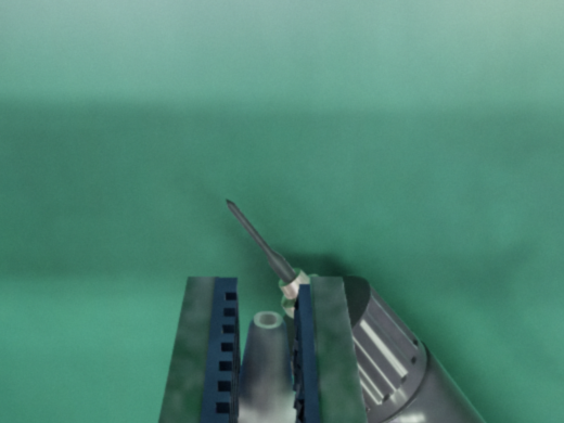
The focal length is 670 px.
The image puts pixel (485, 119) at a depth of 17.1 centimeters.
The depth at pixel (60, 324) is 19.8 centimeters.
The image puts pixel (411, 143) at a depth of 17.4 centimeters.
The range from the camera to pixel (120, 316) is 19.7 centimeters.
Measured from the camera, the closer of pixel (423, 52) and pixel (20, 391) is pixel (423, 52).
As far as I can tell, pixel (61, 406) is 21.3 centimeters from the camera.
